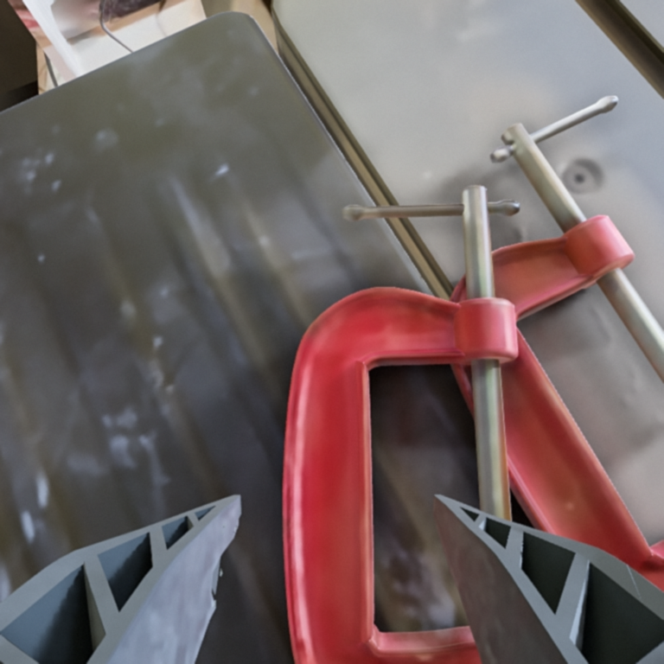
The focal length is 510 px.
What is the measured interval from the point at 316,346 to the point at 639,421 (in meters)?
0.11

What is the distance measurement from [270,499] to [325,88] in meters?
0.16

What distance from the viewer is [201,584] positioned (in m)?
0.09

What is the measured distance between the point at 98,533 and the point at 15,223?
0.396 ft

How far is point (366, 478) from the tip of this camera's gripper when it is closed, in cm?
3.9

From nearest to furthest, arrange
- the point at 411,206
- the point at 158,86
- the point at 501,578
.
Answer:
the point at 501,578 → the point at 411,206 → the point at 158,86

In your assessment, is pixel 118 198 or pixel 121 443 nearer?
pixel 121 443

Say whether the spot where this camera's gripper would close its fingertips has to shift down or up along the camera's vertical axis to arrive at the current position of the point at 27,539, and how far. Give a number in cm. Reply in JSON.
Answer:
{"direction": "down", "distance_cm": 2.9}

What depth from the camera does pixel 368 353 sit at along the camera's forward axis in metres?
0.16

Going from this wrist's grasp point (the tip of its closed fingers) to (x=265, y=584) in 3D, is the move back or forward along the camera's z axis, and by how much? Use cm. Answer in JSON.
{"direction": "forward", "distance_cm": 4.7}

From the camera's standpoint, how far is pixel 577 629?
0.216 feet

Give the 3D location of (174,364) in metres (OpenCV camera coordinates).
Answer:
(-0.055, 0.011, 0.179)

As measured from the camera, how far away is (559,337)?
176mm

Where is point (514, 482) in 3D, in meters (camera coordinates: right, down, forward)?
(0.055, 0.045, 0.154)

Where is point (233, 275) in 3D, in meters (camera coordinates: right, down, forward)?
(-0.036, -0.021, 0.188)

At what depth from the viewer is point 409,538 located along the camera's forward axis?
0.16m

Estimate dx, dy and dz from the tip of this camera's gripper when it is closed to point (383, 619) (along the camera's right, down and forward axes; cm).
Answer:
(1.4, 4.8, 4.2)

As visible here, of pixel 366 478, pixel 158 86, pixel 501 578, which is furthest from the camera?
pixel 158 86

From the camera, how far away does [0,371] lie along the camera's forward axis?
18.0cm

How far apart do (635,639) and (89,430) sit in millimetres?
163

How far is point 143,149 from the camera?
0.674ft

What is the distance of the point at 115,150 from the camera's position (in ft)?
0.68

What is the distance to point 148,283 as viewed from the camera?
0.618ft

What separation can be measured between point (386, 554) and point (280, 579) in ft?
0.11

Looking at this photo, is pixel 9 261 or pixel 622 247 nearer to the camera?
pixel 622 247

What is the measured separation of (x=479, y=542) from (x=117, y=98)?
217mm

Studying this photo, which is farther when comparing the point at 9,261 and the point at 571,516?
the point at 9,261
